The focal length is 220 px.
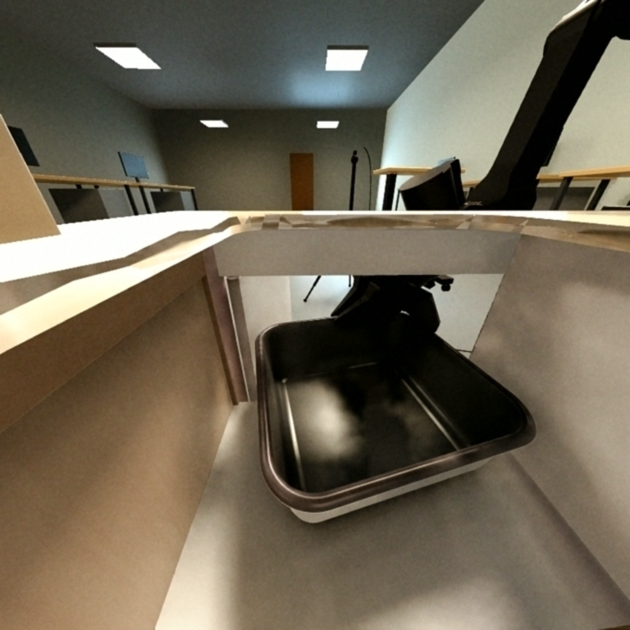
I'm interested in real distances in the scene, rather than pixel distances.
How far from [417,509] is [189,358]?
9.38 inches

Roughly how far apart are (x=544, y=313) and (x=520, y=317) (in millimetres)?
23

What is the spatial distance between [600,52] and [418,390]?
0.401 metres

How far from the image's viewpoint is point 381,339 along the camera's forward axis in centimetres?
35.6

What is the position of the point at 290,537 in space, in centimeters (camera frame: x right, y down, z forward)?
(-2.0, 17.9, 17.8)

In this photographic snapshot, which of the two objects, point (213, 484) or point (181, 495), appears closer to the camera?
point (181, 495)

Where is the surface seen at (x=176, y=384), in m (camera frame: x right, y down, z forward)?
(-0.105, 0.053, 0.169)

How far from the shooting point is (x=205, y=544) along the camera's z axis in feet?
0.574

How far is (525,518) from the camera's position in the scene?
0.190m

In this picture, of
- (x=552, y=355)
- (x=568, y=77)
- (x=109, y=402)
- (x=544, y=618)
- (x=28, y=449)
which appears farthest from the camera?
(x=568, y=77)

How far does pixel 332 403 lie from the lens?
0.288 meters

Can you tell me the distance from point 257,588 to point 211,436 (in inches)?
4.64

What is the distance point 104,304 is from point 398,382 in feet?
1.063

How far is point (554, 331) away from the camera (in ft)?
0.639

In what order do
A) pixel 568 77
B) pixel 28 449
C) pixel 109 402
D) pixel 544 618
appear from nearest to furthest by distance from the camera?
pixel 28 449, pixel 109 402, pixel 544 618, pixel 568 77

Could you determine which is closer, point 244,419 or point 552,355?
point 552,355

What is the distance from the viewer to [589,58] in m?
0.222

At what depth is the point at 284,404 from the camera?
283mm

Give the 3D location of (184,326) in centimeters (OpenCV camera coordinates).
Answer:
(-10.6, 1.0, 18.0)

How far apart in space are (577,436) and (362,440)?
0.178 meters

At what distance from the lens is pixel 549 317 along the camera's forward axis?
199 millimetres

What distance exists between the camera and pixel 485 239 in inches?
8.92

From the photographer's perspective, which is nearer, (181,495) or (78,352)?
(78,352)
